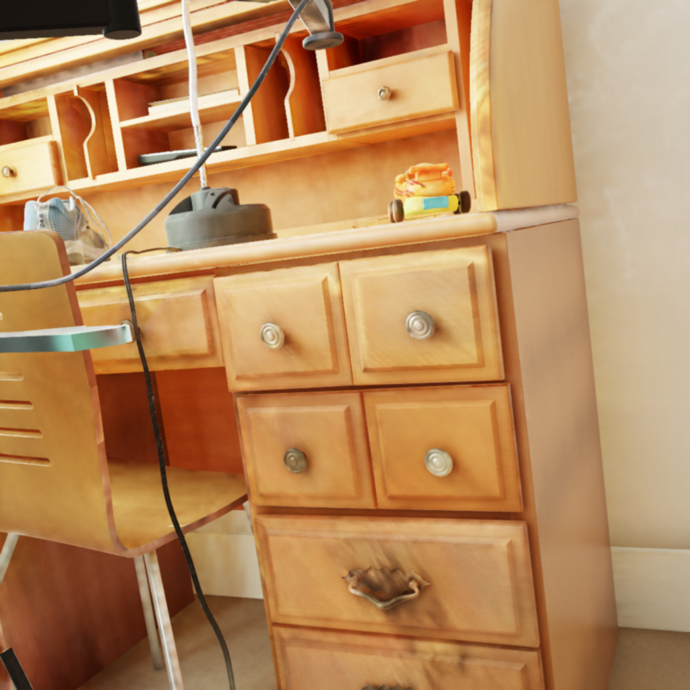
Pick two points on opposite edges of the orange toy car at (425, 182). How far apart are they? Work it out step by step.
True size ≈ 6.6 cm
Edges: (423, 163), (430, 216)
Apparent size = √((430 − 423)² + (216 − 163)²) = 53 px
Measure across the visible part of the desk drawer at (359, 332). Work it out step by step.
True size ≈ 14.3 cm
Edges: (351, 259), (365, 384)
Apparent size = √((365 − 351)² + (384 − 259)²) = 126 px
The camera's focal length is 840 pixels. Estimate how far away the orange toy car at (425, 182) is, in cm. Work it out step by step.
Distance from the camera = focal length × true size / apparent size = 840 × 6.6 / 53 = 104.6 cm
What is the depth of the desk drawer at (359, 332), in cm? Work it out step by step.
Distance from the camera = focal length × true size / apparent size = 840 × 14.3 / 126 = 95.3 cm
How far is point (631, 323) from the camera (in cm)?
136.4
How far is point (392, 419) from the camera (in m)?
0.96
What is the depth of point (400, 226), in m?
0.91
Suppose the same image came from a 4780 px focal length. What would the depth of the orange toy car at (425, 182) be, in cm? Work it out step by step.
Distance from the camera = focal length × true size / apparent size = 4780 × 6.6 / 53 = 595.2 cm
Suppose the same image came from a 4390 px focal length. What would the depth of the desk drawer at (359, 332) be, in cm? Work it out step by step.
Distance from the camera = focal length × true size / apparent size = 4390 × 14.3 / 126 = 498.2 cm
